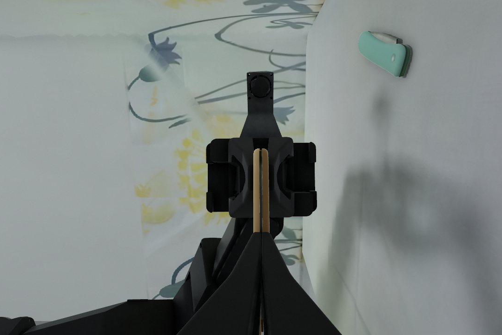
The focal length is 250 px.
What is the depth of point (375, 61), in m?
0.234
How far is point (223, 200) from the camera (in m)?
0.239
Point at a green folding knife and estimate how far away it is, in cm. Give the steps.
Position in the image: (389, 48)
Endpoints: (376, 64), (393, 37)
Span in the image = sqrt((393 - 376)^2 + (64 - 37)^2) = 32 px
Actual span ≈ 2.7 cm
Depth = focal length * actual span / span in the image = 250 * 2.7 / 32 = 21.1 cm
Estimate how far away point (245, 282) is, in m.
0.068
